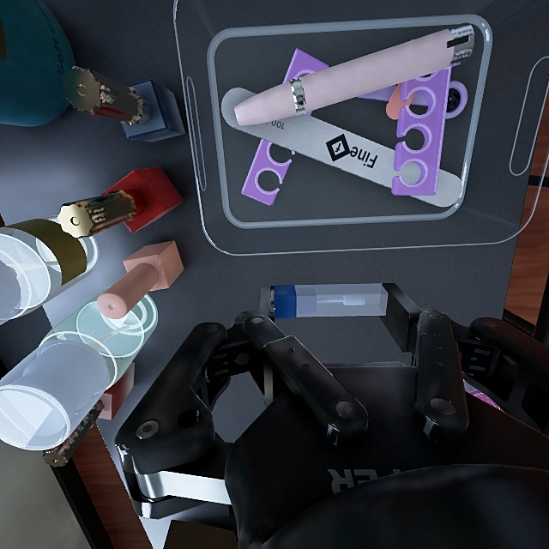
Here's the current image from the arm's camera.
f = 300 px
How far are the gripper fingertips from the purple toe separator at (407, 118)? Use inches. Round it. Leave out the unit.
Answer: 5
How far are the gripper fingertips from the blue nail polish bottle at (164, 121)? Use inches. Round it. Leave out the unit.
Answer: 5
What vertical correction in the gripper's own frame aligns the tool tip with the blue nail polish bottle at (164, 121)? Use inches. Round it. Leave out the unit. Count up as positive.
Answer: 4
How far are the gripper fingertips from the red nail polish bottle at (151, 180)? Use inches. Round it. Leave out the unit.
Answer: 5
